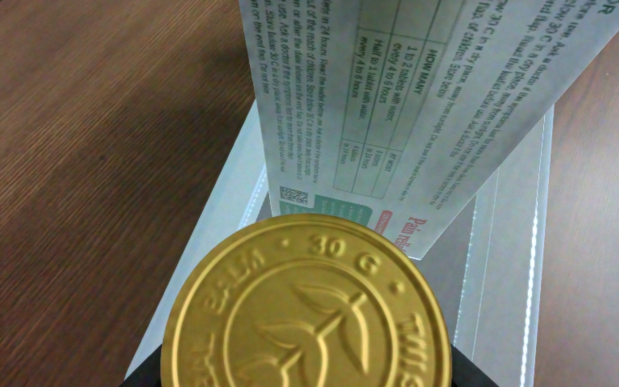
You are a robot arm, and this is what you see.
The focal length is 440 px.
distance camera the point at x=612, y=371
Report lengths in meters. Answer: About 0.226 m.
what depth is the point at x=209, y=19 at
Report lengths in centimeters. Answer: About 33.1 cm.
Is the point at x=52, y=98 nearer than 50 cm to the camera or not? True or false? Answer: True.
